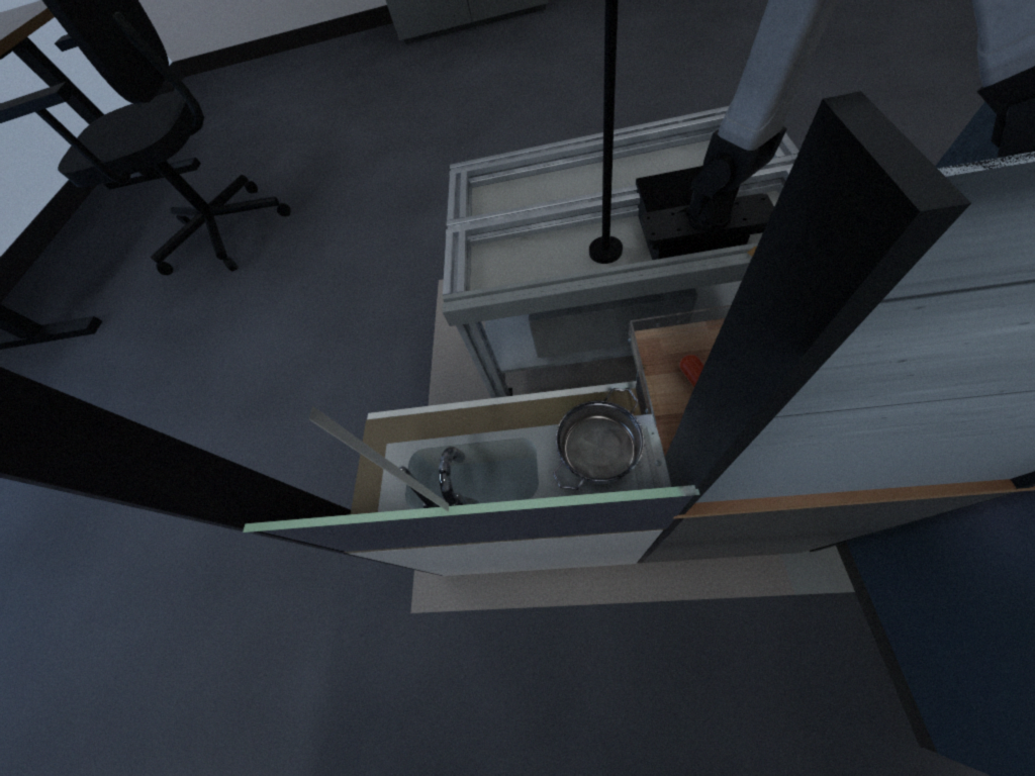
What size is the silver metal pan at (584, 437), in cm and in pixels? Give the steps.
Actual size ~ 9.8 cm
Edges: (556, 447), (642, 429)
Size in the image = sqrt((642 - 556)**2 + (447 - 429)**2) = 88 px
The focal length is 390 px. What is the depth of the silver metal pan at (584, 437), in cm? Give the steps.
Distance = focal length * actual size / size in the image = 390 * 9.8 / 88 = 43.4 cm
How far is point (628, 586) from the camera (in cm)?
85.9
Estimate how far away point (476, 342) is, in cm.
81.1
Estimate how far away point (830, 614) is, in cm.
77.5
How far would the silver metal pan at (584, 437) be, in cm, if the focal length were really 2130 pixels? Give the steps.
Distance = focal length * actual size / size in the image = 2130 * 9.8 / 88 = 237.2 cm
